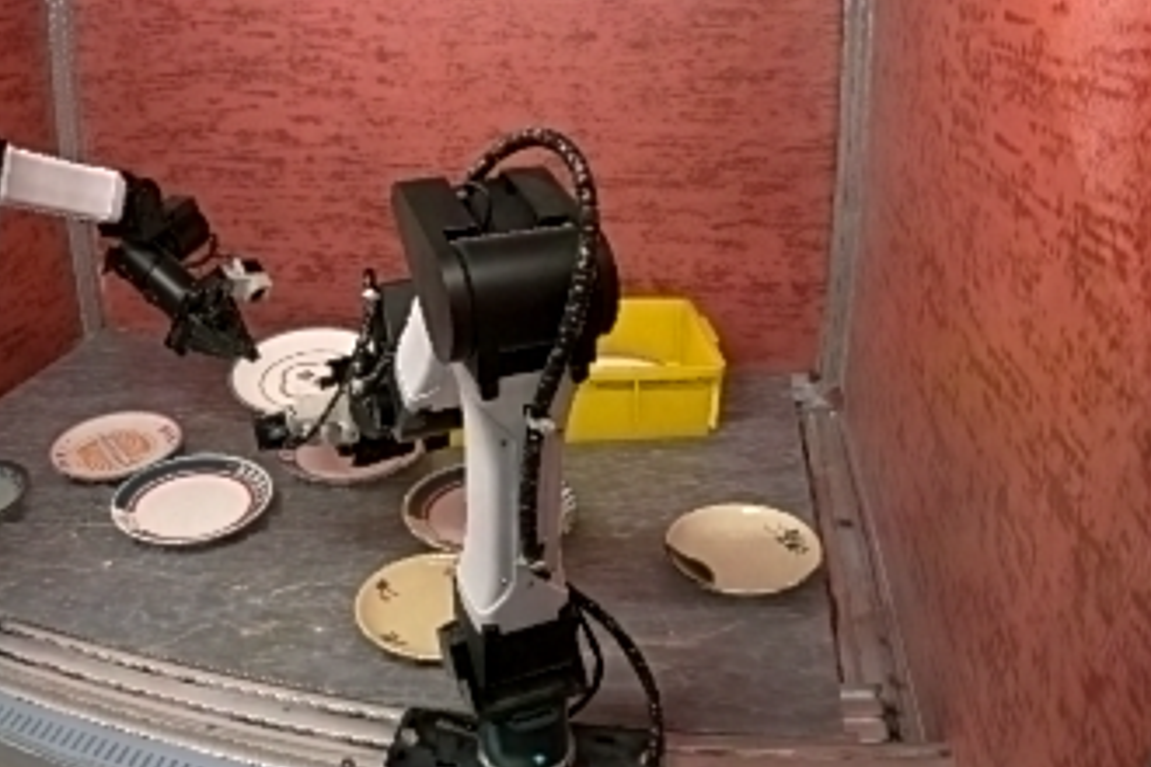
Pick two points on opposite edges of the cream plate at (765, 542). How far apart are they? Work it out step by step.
Physical size ≈ 14.8 cm
Opposite edges: (667, 550), (819, 550)
Apparent size = 819 - 667 = 152 px
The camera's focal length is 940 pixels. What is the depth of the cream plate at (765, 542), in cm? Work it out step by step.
Depth = focal length * physical size / apparent size = 940 * 14.8 / 152 = 91.5 cm
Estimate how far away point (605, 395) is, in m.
1.089
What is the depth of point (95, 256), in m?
1.409
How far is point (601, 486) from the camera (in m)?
1.012
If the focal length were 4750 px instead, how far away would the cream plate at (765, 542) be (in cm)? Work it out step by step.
Depth = focal length * physical size / apparent size = 4750 * 14.8 / 152 = 462.5 cm
